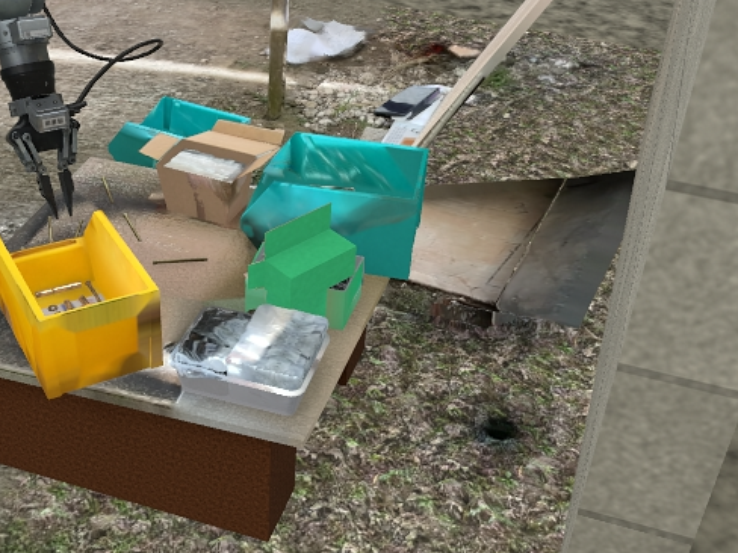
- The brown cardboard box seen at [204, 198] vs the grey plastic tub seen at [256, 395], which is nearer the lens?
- the grey plastic tub
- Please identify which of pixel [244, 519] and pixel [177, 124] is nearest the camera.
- pixel [244, 519]
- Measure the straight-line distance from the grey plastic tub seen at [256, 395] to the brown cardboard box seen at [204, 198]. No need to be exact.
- roughly 0.4 meters
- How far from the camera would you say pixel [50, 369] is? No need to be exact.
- roughly 1.2 meters
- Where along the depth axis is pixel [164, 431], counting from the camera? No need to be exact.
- roughly 1.3 meters
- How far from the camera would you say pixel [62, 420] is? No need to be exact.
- roughly 1.4 meters
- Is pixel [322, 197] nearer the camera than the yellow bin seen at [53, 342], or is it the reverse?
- the yellow bin seen at [53, 342]
